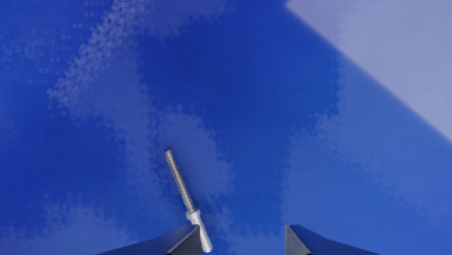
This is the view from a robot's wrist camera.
[INFO] finger alignment to pixel (375, 95): 5.2 centimeters to the right, then 3.3 centimeters up
[INFO] fingertip plane to pixel (375, 95): 5.9 centimeters
